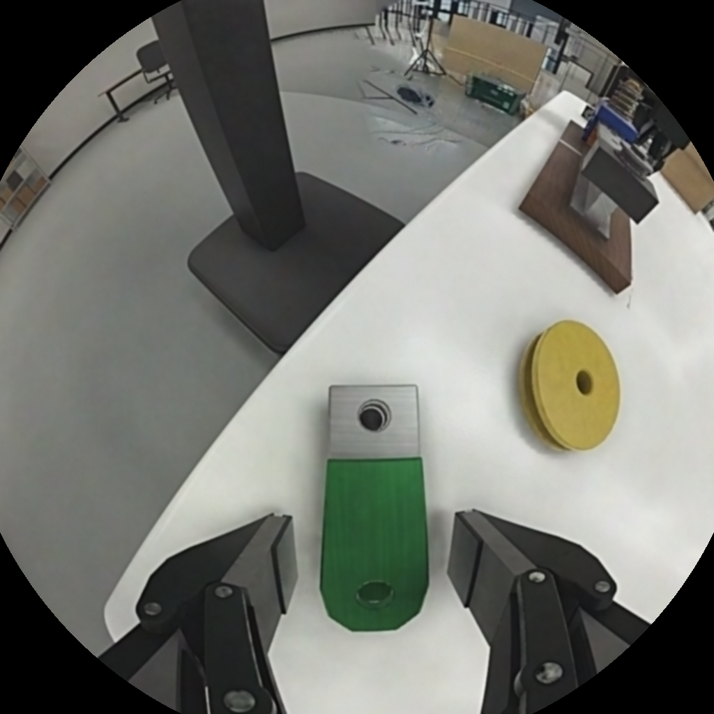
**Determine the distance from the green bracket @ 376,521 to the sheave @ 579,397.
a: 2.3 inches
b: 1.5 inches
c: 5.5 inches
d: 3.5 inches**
d: 3.5 inches

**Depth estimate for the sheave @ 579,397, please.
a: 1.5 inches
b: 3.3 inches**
b: 3.3 inches

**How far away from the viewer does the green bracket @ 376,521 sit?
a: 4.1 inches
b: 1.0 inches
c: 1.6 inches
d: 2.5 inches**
d: 2.5 inches

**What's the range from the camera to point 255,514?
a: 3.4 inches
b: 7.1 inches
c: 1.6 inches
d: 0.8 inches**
a: 3.4 inches

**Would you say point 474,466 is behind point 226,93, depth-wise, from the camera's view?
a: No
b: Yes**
a: No

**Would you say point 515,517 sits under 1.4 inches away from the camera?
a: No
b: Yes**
a: No

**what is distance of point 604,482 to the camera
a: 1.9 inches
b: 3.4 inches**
b: 3.4 inches

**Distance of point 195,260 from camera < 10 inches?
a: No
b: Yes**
a: No

